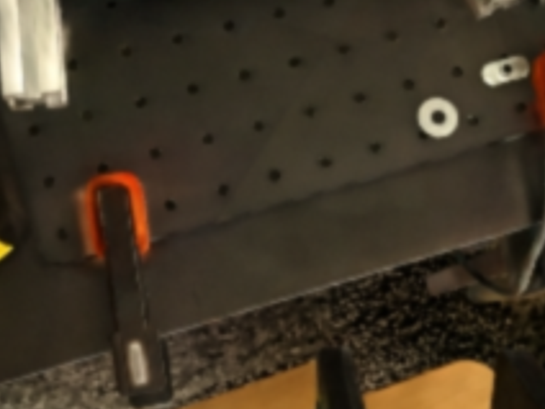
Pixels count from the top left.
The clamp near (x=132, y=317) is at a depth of 0.36 m.
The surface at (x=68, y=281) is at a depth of 0.40 m.
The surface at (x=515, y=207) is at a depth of 0.43 m.
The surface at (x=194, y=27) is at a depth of 0.41 m.
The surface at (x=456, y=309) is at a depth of 1.26 m.
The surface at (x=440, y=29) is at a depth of 0.43 m.
